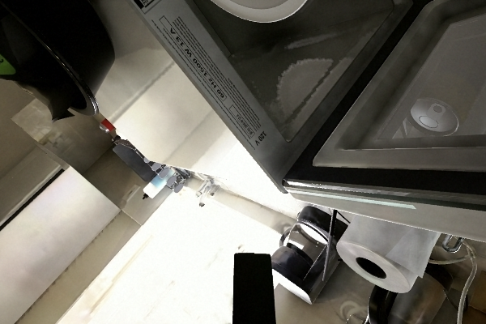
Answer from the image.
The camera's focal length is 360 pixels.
Is the spot at <353, 11> leftward or rightward of the gripper? -> right
I'm aiming for the spot at <145, 74>: left or right from here? -> left
Ignoring left-right and up-down, how far ahead of the fingers along the gripper's pointing direction is the spot at <145, 74> in cm? -> 22.4 centimeters
Tell me how much farther the gripper must advance to line up with the spot at <353, 11>. Answer in cm. -> 38.8 centimeters
If I wanted my jaws lined up with the spot at <236, 134>, how far would I slide sideways in cm? -> 0.9 centimeters left
How far is the spot at <236, 134> beyond where the jaws currently end, along the gripper axis in cm? -> 17.3 centimeters
